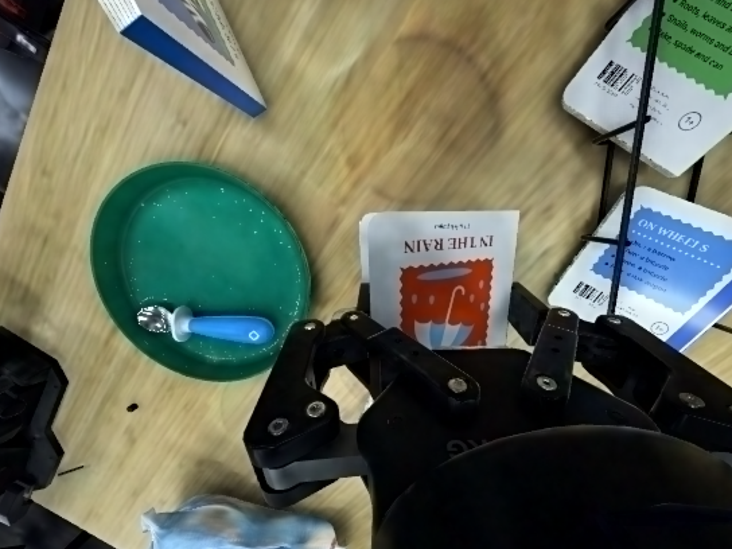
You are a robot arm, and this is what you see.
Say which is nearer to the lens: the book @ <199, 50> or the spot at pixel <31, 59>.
the book @ <199, 50>
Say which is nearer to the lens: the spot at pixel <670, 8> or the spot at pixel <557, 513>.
the spot at pixel <557, 513>
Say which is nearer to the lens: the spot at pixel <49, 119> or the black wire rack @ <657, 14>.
the black wire rack @ <657, 14>
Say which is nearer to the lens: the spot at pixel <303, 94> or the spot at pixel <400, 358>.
the spot at pixel <400, 358>
